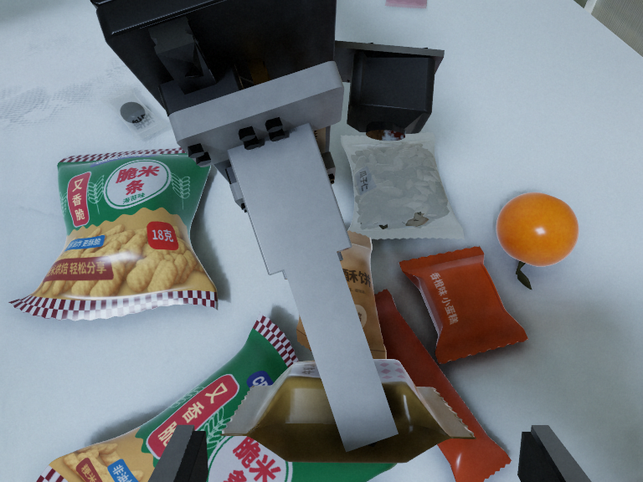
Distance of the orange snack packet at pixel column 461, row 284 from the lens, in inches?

12.8 inches

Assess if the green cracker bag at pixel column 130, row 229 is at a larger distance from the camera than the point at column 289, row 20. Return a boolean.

true

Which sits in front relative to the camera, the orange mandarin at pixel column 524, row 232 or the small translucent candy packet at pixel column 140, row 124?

the orange mandarin

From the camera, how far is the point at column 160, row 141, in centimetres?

41.8 centimetres

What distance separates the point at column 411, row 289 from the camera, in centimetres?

34.7 centimetres

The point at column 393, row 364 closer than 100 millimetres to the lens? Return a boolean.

false

